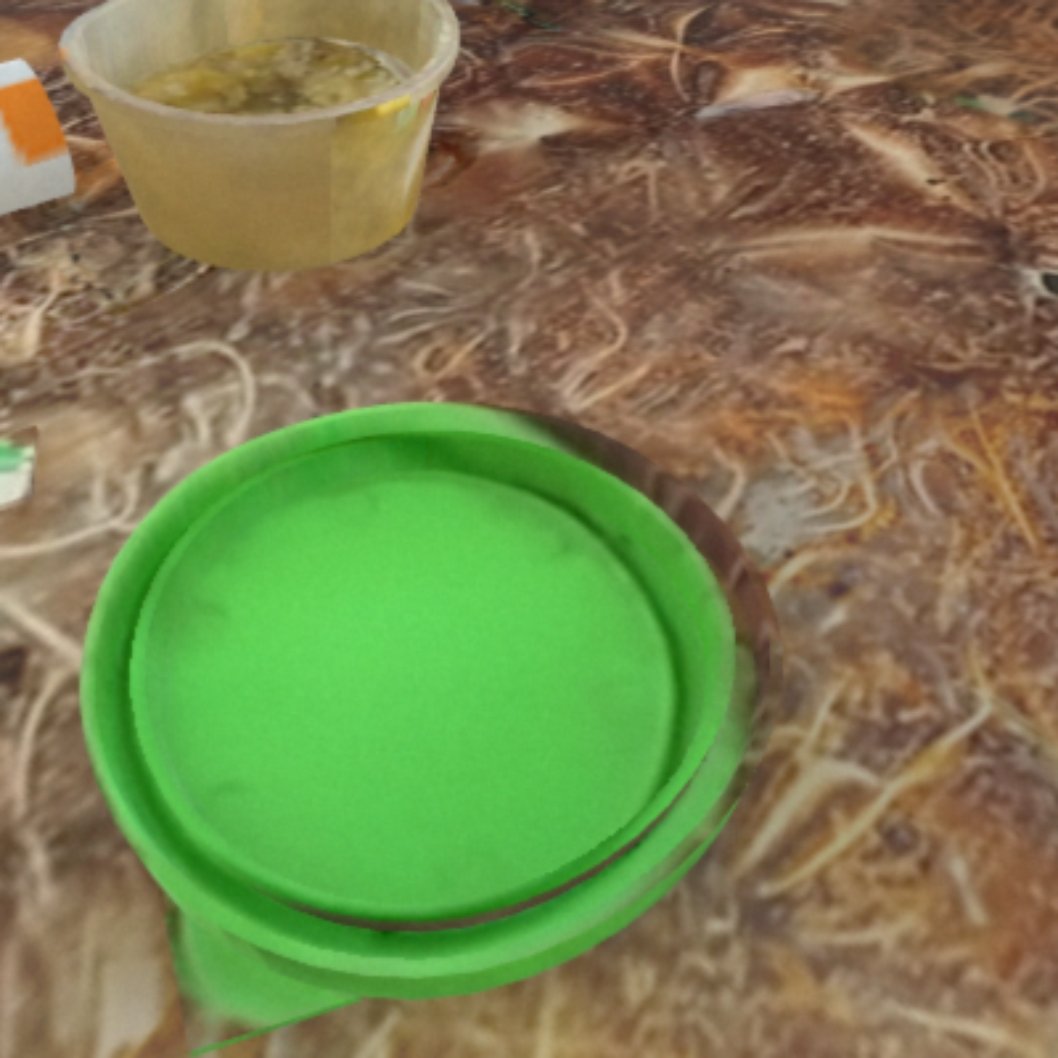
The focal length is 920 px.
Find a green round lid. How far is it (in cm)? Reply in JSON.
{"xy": [519, 694], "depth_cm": 11.0}
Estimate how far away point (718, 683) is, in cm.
10.3
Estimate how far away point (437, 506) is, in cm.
12.9
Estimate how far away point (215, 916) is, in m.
0.087
